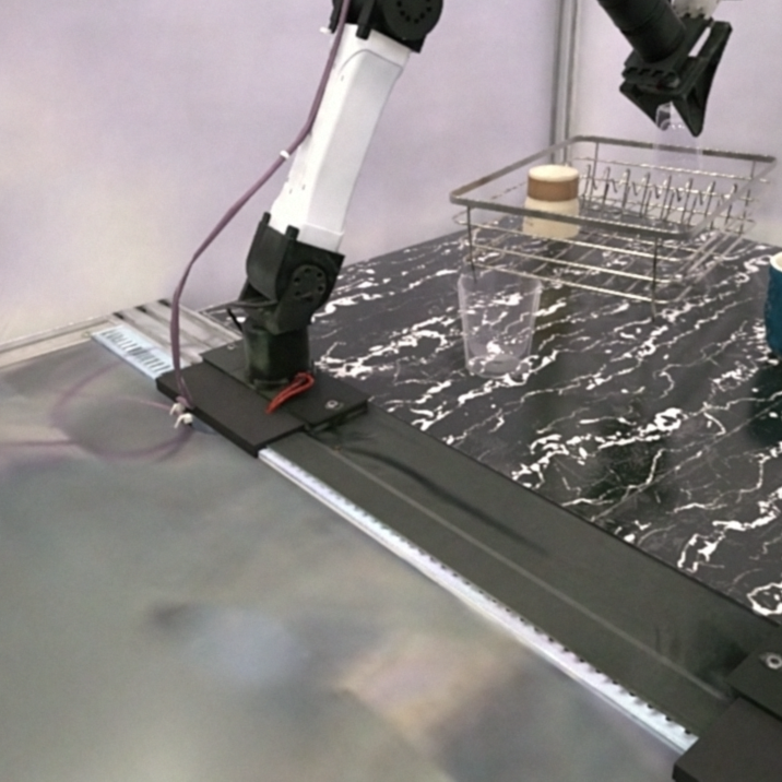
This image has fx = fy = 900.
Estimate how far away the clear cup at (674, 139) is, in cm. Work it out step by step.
Physical span ≈ 5.4 cm
Edges: (654, 137), (700, 142)
Apparent span = √((700 − 654)² + (142 − 137)²) = 46 px
Distance from the camera = focal length × physical span ÷ apparent span = 900 × 5.4 ÷ 46 = 105.7 cm
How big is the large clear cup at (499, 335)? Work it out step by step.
Physical span ≈ 11.6 cm
Edges: (499, 268), (499, 377)
Apparent span = 377 − 268 = 109 px
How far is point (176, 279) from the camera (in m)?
1.135
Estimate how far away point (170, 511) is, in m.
0.714
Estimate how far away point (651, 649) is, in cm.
56.7
